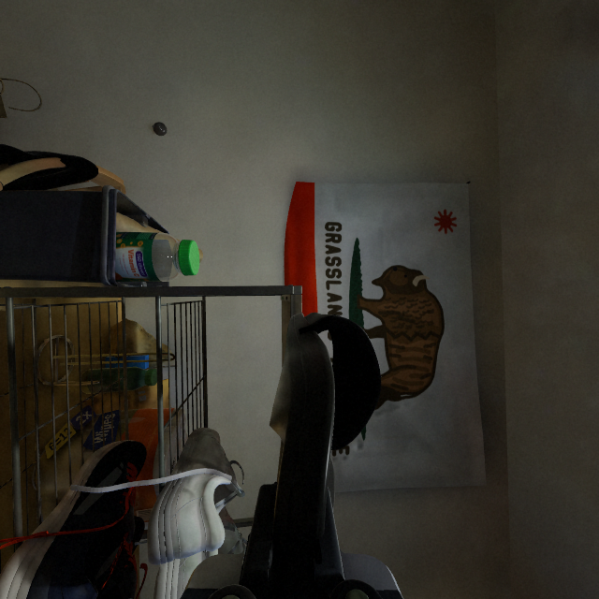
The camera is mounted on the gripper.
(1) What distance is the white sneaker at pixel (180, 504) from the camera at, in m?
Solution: 0.347m from the camera.
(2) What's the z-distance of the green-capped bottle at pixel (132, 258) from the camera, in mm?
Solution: That's 380mm.
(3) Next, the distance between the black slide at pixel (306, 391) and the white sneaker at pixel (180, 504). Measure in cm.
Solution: The distance is about 37.7cm.
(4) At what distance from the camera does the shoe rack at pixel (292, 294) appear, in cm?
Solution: About 39.8cm from the camera.
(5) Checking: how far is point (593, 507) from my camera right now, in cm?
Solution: About 89.8cm.
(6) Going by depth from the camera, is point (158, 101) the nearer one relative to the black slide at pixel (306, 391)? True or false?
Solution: false
